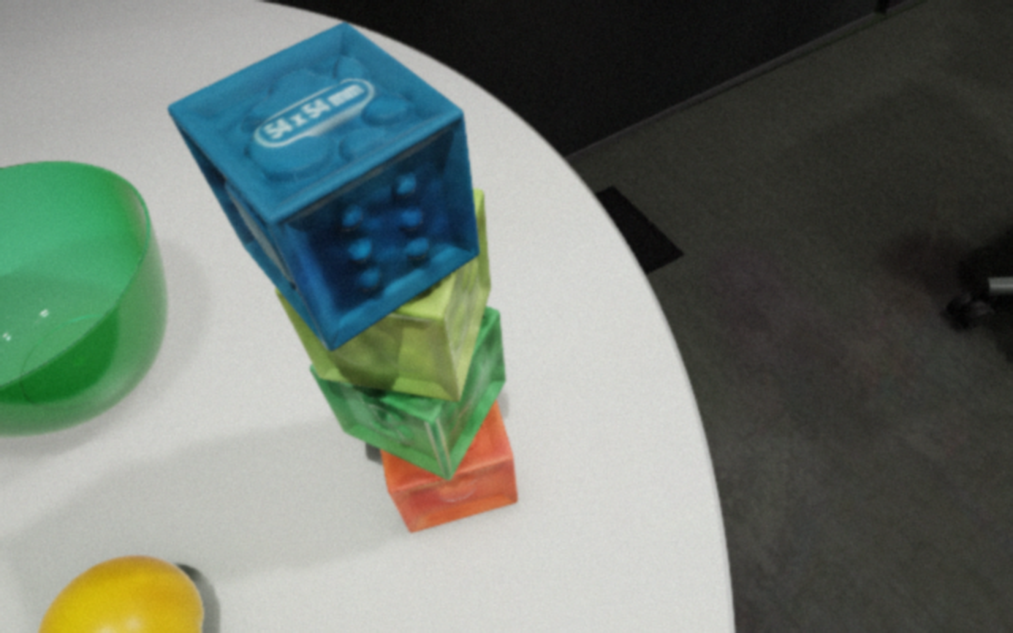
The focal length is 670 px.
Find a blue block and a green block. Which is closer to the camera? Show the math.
Blue block: pixel (344, 119), depth ≈ 16.5 cm
Green block: pixel (448, 424), depth ≈ 26.1 cm
Compare the depths: 16.5 < 26.1
Closer to the camera: blue block
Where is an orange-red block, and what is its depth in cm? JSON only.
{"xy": [494, 473], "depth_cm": 29.8}
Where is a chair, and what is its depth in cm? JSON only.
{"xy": [961, 304], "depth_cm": 120.6}
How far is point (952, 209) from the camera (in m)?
1.40
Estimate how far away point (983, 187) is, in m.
1.43
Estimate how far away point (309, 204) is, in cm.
14.8
